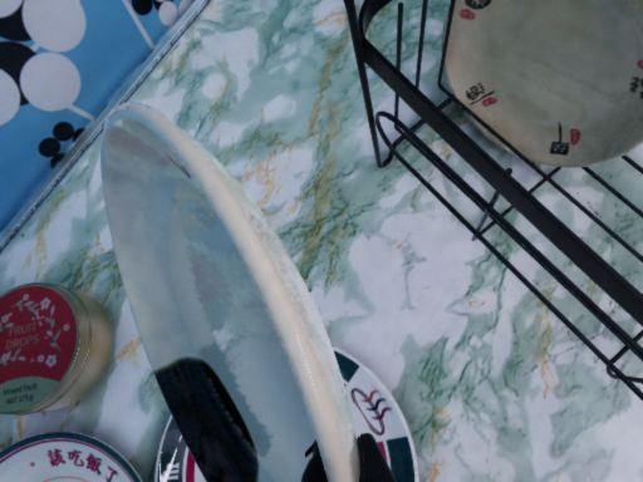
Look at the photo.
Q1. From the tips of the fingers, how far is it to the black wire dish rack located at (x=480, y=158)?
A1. 138mm

